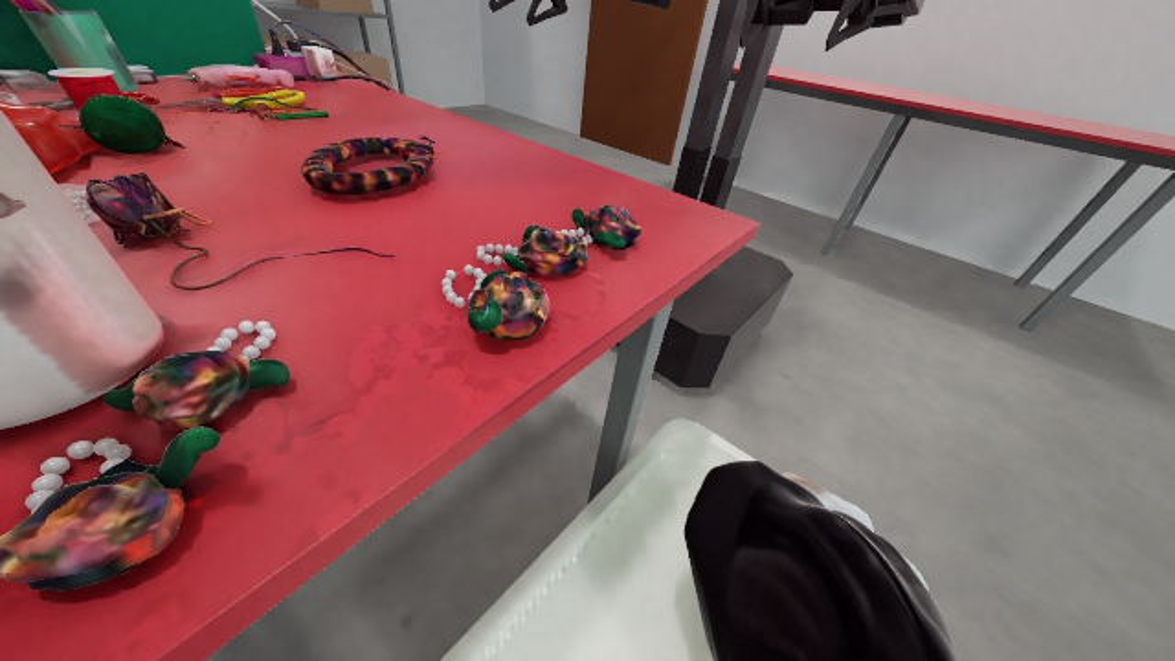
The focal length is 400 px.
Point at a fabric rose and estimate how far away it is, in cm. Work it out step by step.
Position in the image: (520, 305)
Edges: (470, 302), (548, 302)
Size in pixels = 548 − 470 = 78 px
Actual size ≈ 4.8 cm
Depth = focal length × actual size / size in pixels = 400 × 4.8 / 78 = 24.6 cm
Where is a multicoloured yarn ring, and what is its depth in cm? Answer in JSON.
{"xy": [347, 184], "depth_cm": 35.7}
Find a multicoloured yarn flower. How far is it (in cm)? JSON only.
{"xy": [127, 504], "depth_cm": 12.9}
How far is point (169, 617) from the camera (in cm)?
12.6
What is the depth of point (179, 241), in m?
0.29
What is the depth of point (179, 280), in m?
0.26
